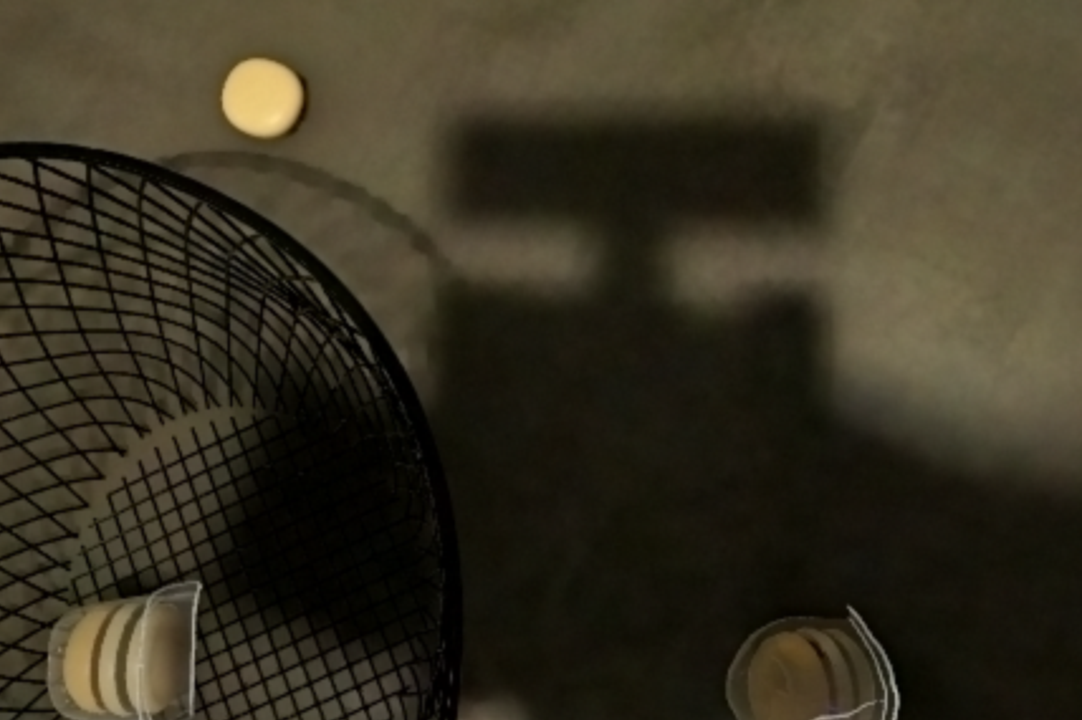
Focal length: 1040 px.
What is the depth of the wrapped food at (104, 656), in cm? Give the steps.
Real size: about 3.8 cm
Endpoints: (48, 653), (194, 661)
Size in pixels = sqrt((194 - 48)^2 + (661 - 653)^2) = 146 px
Depth = focal length * real size / size in pixels = 1040 * 3.8 / 146 = 27.1 cm
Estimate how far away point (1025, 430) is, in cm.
27.6
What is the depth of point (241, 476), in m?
0.296
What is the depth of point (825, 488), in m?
0.280
